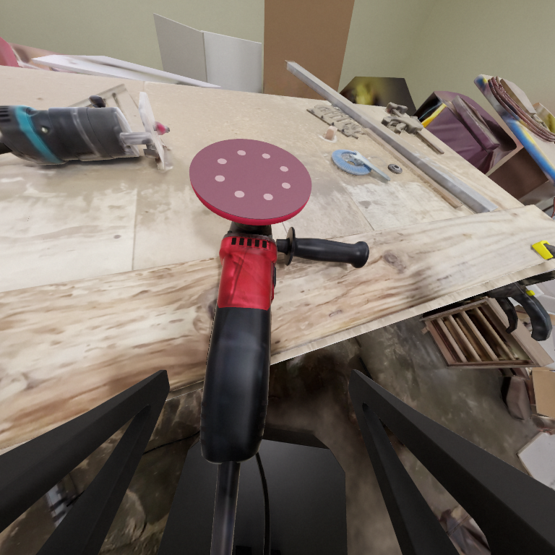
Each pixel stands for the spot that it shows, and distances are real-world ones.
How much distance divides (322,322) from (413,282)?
6.86 inches

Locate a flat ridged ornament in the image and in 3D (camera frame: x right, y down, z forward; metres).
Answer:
(329, 110), at (0.182, -0.577, 0.615)

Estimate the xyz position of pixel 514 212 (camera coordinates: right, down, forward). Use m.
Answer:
(0.586, -0.160, 0.440)

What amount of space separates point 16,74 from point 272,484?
138.8cm

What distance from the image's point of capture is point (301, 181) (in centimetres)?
17.3

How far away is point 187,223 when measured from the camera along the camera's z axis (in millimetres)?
289

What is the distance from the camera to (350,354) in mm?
1153

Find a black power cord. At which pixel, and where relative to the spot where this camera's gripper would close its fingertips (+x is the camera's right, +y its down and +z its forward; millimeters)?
[266, 545], offset (-2, 201, 73)

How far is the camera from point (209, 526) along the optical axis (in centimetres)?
57.3

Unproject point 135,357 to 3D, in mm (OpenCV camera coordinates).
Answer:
(-140, 79, 175)

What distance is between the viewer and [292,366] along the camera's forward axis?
1.063 meters

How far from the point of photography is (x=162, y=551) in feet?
1.760

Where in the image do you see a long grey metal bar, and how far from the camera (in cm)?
(449, 186), 47.1 cm

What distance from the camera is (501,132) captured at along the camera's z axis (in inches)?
37.12

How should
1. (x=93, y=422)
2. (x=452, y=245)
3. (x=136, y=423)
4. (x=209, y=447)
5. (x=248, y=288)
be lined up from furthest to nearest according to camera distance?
1. (x=452, y=245)
2. (x=248, y=288)
3. (x=209, y=447)
4. (x=136, y=423)
5. (x=93, y=422)

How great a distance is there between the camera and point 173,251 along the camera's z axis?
261mm

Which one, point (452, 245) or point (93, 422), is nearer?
point (93, 422)

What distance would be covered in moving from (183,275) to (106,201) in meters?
0.207

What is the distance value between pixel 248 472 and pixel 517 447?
5.253 feet

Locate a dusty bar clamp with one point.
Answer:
(413,124)

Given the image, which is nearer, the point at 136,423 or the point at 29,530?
the point at 136,423
